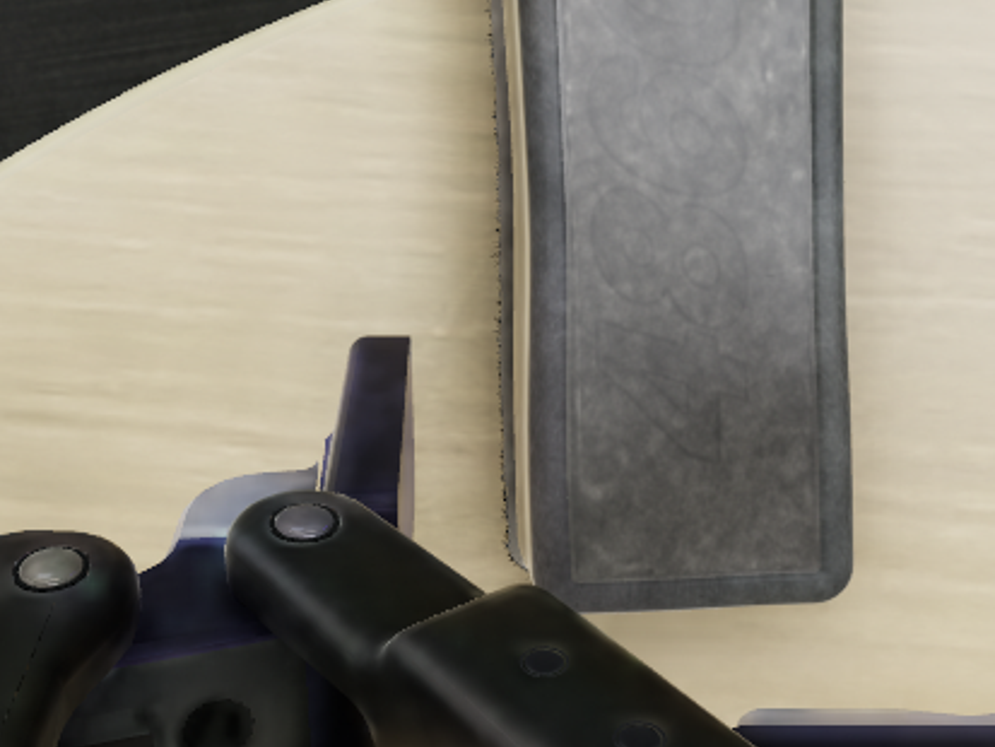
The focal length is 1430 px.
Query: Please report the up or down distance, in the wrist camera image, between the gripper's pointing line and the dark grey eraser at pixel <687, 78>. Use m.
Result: Up by 0.023 metres
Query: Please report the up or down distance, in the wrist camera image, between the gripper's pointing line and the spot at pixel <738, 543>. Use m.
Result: Down by 0.042 metres
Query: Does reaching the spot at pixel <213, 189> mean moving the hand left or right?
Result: Left
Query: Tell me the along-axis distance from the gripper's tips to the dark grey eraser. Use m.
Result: 0.051 metres
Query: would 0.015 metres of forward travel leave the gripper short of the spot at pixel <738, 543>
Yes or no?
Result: Yes
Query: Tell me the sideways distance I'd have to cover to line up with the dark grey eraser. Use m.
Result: Left by 0.002 metres
